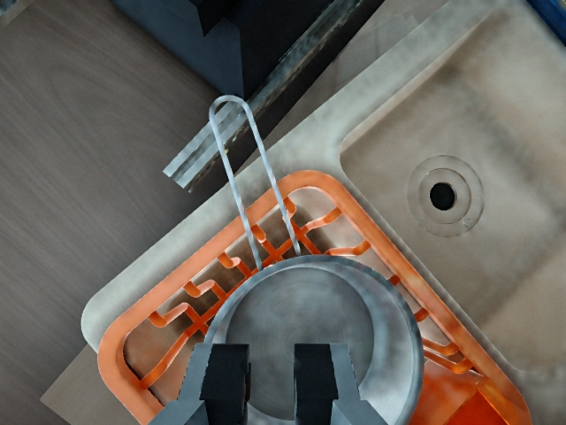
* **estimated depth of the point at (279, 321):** 6.0 inches.
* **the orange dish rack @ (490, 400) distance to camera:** 5.1 inches.
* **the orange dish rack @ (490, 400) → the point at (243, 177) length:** 5.7 inches.
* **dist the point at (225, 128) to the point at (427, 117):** 5.7 inches.
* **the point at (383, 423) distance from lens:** 2.5 inches.
